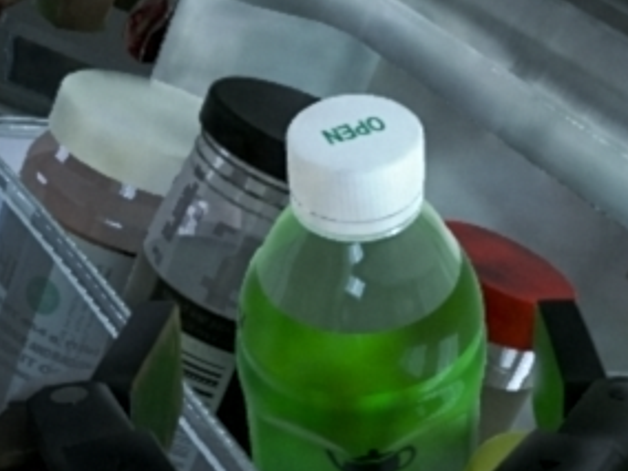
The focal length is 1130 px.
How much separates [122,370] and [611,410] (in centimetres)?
7.3

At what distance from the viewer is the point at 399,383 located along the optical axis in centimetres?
26.9

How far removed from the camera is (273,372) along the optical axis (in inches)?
10.90

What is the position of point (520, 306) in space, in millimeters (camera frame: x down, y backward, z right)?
(23, -372, 68)

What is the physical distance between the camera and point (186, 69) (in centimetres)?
48.8

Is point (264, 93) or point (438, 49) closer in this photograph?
point (264, 93)

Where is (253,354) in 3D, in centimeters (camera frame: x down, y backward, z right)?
(2.9, -28.2, -1.5)

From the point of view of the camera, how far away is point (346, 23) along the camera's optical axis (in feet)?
1.451

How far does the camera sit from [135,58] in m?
0.838

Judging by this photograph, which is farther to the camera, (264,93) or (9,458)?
(264,93)

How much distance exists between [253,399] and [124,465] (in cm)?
15.4

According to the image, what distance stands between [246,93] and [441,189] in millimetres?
174

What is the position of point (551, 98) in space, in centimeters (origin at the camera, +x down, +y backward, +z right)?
(-4.6, -37.4, 7.9)

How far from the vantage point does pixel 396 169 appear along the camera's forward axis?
249 millimetres

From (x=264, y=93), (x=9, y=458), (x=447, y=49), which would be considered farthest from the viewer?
(x=447, y=49)

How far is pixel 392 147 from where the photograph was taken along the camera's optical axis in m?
0.252

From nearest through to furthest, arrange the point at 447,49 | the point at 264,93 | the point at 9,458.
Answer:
1. the point at 9,458
2. the point at 264,93
3. the point at 447,49

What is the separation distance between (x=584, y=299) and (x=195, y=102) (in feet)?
0.574

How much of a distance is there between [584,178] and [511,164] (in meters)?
0.122

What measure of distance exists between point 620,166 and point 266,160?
0.112 metres

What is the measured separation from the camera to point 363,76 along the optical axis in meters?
0.535

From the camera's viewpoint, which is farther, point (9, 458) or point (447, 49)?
point (447, 49)

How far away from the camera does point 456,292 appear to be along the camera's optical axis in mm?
275
